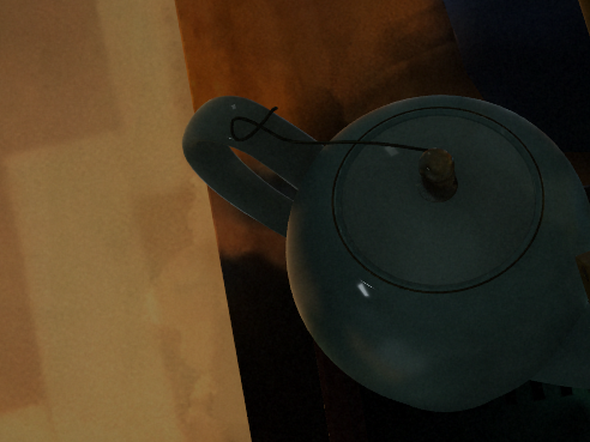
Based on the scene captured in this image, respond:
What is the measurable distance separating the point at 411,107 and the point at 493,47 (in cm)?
15.8

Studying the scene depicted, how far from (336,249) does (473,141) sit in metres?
0.060

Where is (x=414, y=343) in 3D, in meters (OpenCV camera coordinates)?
(0.040, 0.041, 0.991)

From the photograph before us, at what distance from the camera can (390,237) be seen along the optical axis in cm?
99.0

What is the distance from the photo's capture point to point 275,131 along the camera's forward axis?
1.030 meters

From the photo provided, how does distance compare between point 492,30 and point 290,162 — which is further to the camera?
point 492,30

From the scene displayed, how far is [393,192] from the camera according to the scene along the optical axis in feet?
3.263

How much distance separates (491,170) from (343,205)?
0.169ft

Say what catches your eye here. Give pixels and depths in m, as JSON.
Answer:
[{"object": "teapot lid", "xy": [390, 215], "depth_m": 0.992}, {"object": "blue teapot", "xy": [395, 335], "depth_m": 0.992}]

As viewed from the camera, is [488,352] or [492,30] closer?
[488,352]

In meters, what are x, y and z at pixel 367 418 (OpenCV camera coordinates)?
(0.026, 0.072, 1.077)

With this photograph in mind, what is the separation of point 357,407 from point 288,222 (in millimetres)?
83

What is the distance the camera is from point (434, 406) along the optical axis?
1031 millimetres

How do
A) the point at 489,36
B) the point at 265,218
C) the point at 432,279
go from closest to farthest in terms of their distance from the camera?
the point at 432,279 → the point at 265,218 → the point at 489,36

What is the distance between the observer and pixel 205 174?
1.070 meters

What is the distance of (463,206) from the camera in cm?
98.9

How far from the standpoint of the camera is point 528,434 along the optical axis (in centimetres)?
107.0

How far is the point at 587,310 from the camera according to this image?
102.5cm
